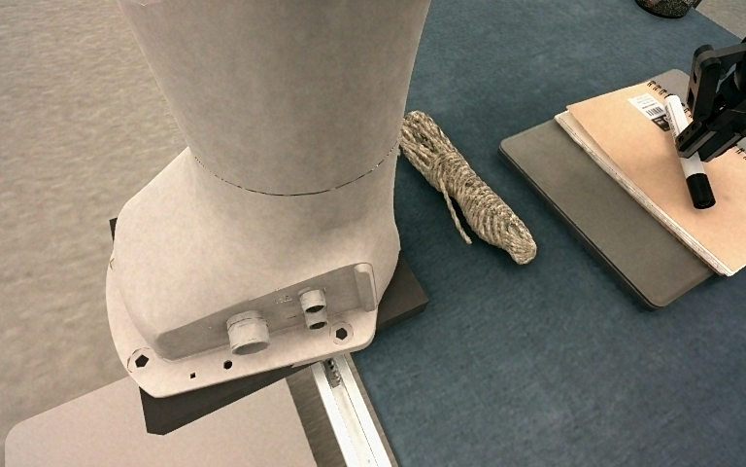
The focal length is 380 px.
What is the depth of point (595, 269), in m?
0.344
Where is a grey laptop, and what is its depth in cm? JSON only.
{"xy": [569, 169], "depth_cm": 38.4}
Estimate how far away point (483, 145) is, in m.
0.415
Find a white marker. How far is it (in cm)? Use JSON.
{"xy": [675, 117], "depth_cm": 39.7}
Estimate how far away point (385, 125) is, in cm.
15.9
